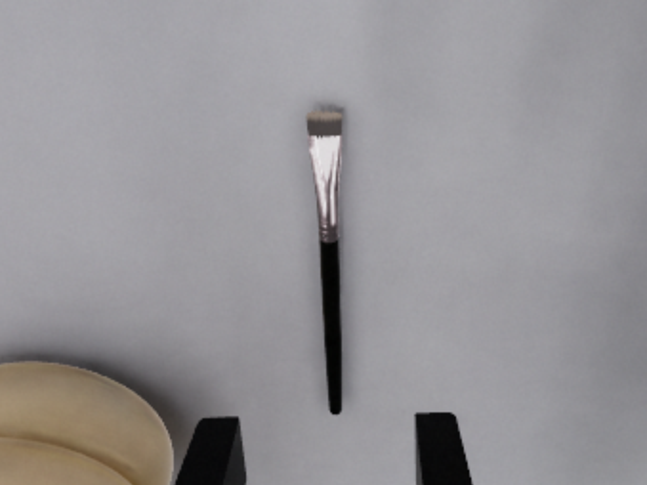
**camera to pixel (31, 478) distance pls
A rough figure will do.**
24cm

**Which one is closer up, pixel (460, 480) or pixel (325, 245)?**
Pixel (460, 480)

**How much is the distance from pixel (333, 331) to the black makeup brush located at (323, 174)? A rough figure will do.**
7cm

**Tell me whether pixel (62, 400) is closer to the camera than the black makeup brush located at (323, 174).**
No

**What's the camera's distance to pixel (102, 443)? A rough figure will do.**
26cm

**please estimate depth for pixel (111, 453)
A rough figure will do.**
26cm

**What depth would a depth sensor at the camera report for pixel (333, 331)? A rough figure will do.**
25cm

